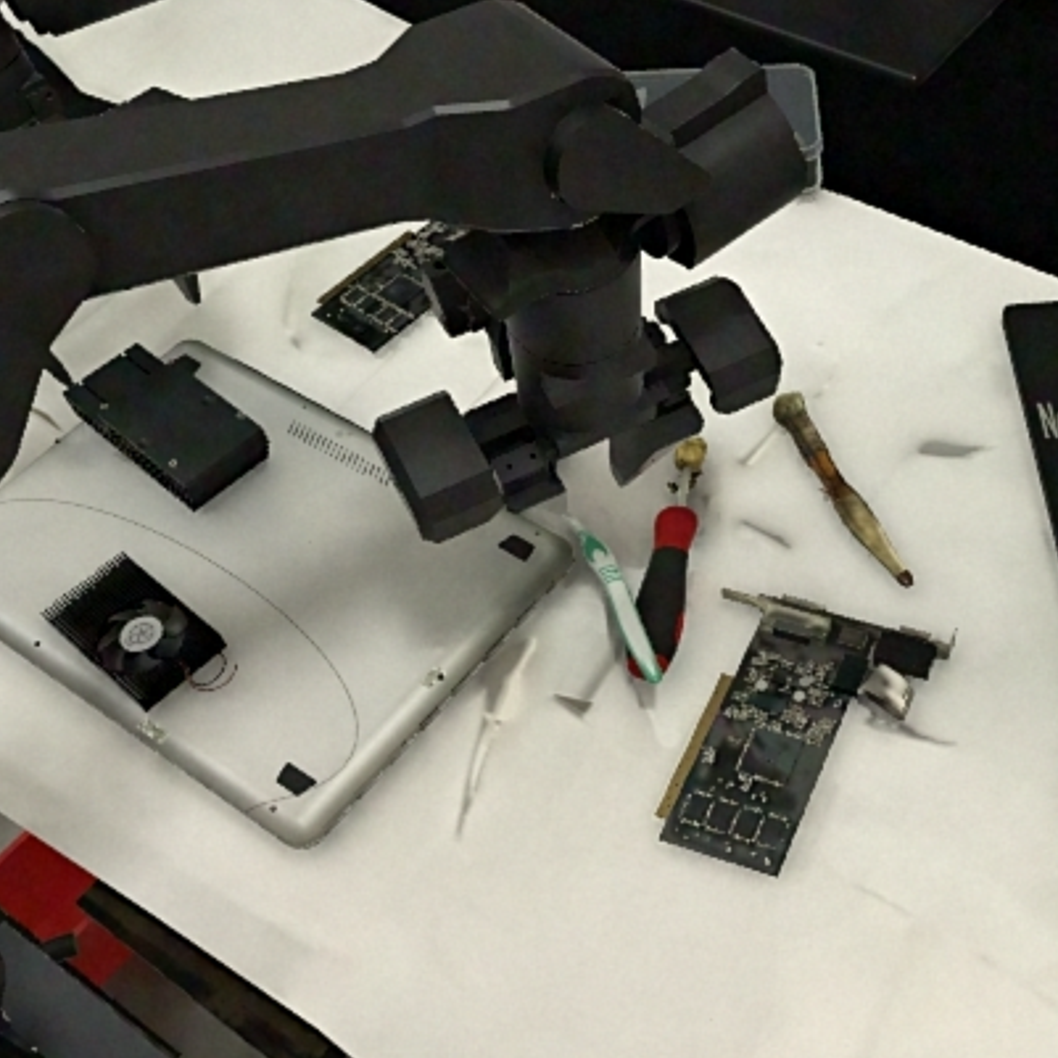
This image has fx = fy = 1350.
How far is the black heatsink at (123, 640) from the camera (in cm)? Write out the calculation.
Actual span ≈ 5.8 cm
Endpoints: (97, 669), (169, 591)
Apparent span = sqrt((169 - 97)^2 + (669 - 591)^2) = 106 px
Distance from the camera = focal length * actual span / apparent span = 1350 * 5.8 / 106 = 73.9 cm
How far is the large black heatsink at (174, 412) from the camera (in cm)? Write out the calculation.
Actual span ≈ 6.2 cm
Endpoints: (134, 462), (200, 383)
Apparent span = sqrt((200 - 134)^2 + (462 - 383)^2) = 103 px
Distance from the camera = focal length * actual span / apparent span = 1350 * 6.2 / 103 = 81.3 cm
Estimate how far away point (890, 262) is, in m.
0.91
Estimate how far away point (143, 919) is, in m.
0.71
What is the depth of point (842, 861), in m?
0.68
